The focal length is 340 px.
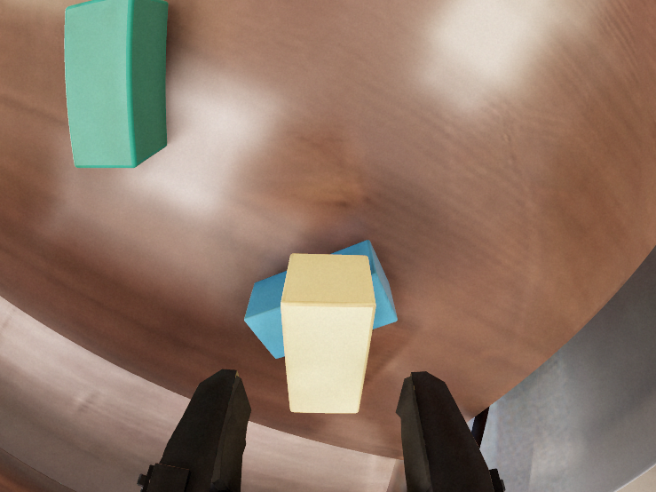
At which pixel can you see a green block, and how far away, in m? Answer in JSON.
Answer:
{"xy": [122, 125], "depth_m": 0.095}

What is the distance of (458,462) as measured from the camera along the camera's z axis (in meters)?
0.07

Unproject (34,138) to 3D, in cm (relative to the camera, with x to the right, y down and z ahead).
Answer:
(-14.5, -5.4, 12.0)

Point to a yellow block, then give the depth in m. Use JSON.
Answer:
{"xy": [312, 287], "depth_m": 0.106}

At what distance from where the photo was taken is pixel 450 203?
14.1 cm

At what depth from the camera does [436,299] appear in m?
0.17

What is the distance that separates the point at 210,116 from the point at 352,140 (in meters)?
0.06

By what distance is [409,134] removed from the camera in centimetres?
12.6

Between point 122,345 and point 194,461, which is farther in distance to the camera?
point 122,345

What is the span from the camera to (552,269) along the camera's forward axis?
16.0 centimetres

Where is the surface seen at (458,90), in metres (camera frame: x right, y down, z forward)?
(0.050, -0.060, 0.116)

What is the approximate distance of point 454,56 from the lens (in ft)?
0.36

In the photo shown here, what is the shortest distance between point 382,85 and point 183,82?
76mm

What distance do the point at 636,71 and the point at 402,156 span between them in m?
0.13

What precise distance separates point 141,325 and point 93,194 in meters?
0.08

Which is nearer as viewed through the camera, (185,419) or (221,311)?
(185,419)

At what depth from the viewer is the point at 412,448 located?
0.08m

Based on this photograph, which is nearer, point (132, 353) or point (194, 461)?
point (194, 461)

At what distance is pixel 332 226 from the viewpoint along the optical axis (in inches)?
5.80
